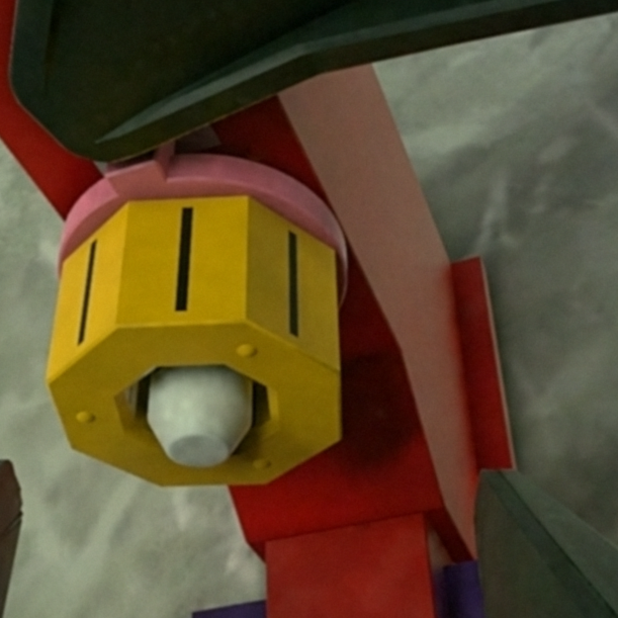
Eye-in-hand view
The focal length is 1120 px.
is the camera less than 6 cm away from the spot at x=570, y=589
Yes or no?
no

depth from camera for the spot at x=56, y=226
Somewhere near 28.5 cm.

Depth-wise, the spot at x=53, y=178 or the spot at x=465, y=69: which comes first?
Going with the spot at x=53, y=178.

